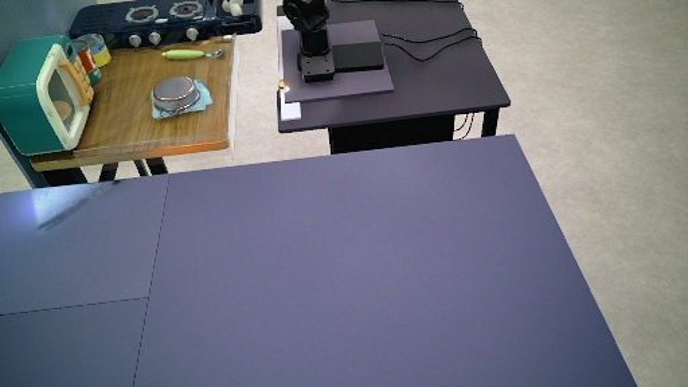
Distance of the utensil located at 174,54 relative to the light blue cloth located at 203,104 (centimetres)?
Around 22.0 cm, point to point.
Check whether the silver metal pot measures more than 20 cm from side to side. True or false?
False
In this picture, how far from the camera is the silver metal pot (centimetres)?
The silver metal pot sits about 116.8 cm away.
